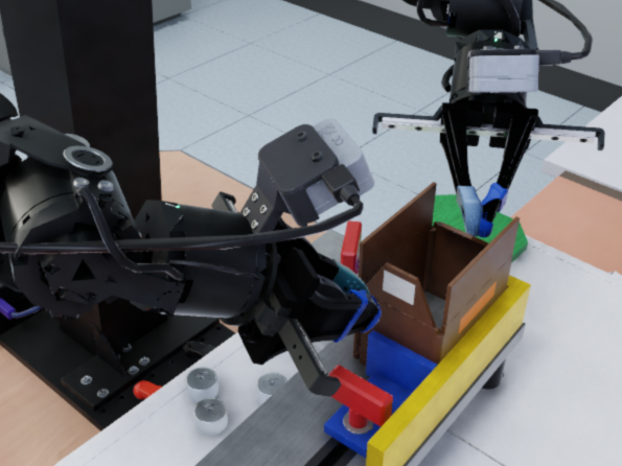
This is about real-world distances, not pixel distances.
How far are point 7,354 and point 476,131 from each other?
0.63 meters

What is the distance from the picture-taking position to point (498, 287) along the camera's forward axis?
560 millimetres

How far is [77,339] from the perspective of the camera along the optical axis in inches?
36.53

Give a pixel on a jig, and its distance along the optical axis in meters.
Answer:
(345, 443), 0.513 meters

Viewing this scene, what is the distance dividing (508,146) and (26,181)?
33.1cm

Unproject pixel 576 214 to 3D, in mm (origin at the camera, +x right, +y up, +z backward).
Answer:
(407, 28, -1201)

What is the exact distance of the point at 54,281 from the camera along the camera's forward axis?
0.35 meters

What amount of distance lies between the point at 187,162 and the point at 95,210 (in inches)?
37.52

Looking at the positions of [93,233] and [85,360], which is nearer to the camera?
[93,233]

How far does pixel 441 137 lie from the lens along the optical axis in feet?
1.99

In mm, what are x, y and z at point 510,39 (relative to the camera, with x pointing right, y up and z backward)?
(148, 144, -584)

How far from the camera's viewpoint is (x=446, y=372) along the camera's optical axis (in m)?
0.51

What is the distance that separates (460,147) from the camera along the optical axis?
55.8 cm

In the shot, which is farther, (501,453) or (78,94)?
(78,94)

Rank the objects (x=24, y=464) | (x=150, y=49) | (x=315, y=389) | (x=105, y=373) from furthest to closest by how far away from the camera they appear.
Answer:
(x=105, y=373)
(x=24, y=464)
(x=150, y=49)
(x=315, y=389)

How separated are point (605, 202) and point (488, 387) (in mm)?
703

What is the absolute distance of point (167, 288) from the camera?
14.77 inches

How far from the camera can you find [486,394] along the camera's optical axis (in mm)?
627

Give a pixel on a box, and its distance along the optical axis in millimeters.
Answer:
[407, 248], 573 millimeters
